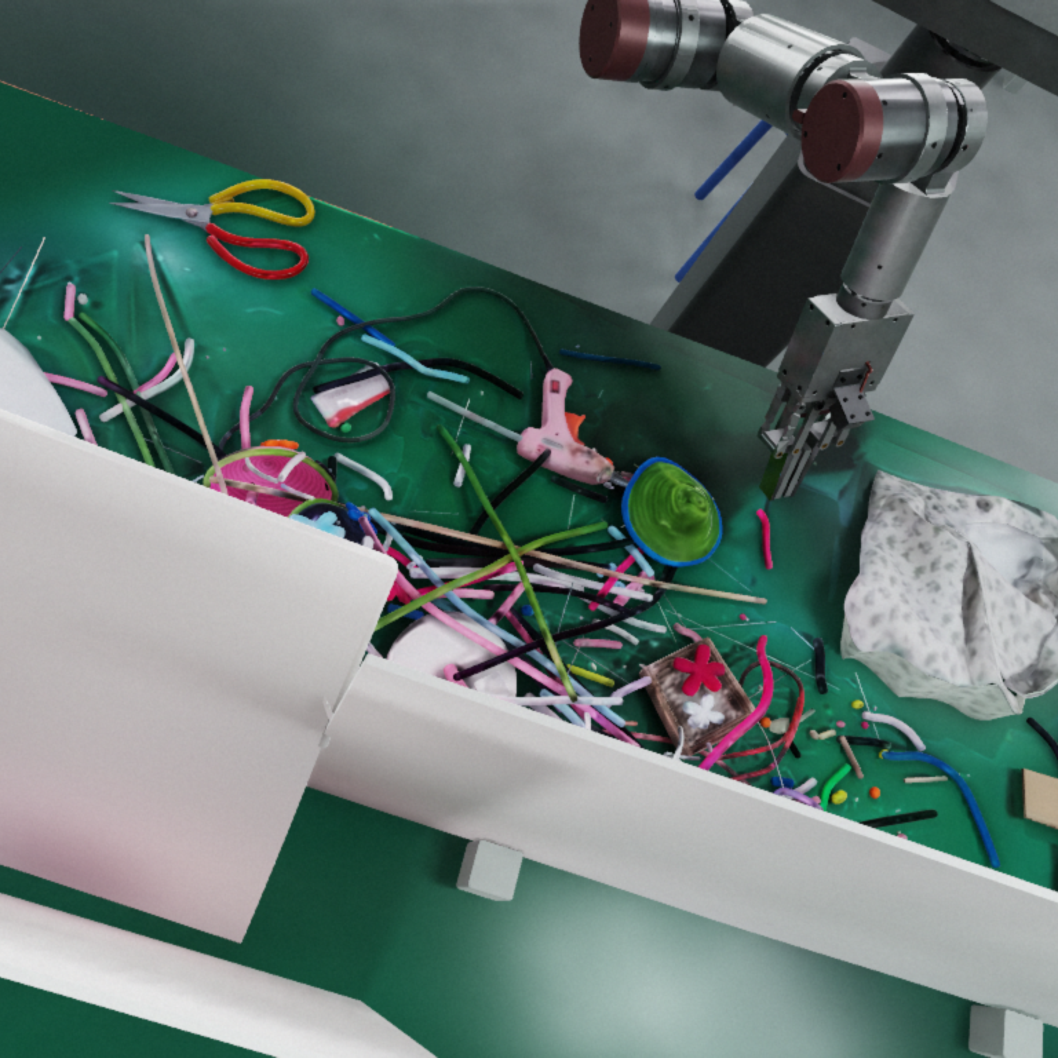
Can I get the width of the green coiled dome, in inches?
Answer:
4.5
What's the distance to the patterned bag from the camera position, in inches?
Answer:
38.7
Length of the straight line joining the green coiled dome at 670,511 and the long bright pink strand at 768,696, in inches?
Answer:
7.9
